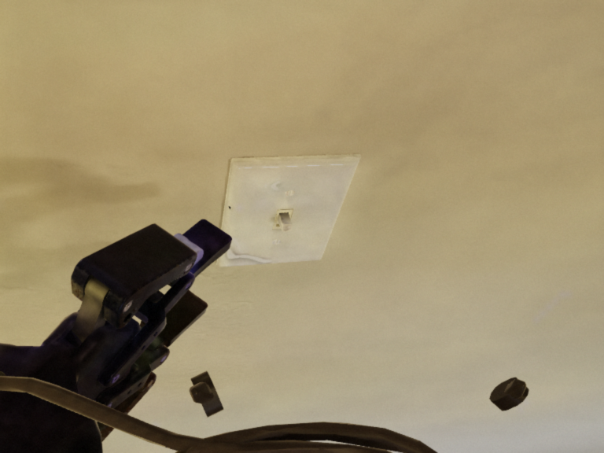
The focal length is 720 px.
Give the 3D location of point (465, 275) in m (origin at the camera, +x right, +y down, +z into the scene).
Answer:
(0.142, 0.043, 0.622)

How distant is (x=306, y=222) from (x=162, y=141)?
0.129 metres

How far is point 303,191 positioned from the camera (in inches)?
18.04

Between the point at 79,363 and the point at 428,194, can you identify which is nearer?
the point at 79,363

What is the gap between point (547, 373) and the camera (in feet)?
3.032

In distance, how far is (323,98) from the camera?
39.2 cm

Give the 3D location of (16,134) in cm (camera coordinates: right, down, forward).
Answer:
(-15.0, -4.8, 37.7)

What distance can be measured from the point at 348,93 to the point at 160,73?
103mm

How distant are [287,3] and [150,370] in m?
0.199

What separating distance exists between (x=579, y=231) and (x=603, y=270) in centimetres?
10.0

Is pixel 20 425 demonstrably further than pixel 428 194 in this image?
No

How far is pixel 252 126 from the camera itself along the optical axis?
0.403 metres

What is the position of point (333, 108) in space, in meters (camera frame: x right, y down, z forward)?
(0.018, -0.066, 0.401)

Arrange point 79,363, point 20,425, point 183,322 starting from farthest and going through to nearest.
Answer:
point 183,322 → point 79,363 → point 20,425

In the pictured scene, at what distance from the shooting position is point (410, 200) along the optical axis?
49.9cm

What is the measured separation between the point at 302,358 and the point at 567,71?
16.57 inches

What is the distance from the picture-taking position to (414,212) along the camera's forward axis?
51.5 centimetres

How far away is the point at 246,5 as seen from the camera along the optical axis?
328 mm

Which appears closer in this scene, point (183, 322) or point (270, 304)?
point (183, 322)

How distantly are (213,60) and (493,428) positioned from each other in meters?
0.947

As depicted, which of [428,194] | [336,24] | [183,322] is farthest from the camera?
[428,194]

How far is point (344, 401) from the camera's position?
0.882 metres

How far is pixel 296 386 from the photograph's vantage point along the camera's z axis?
80.4cm
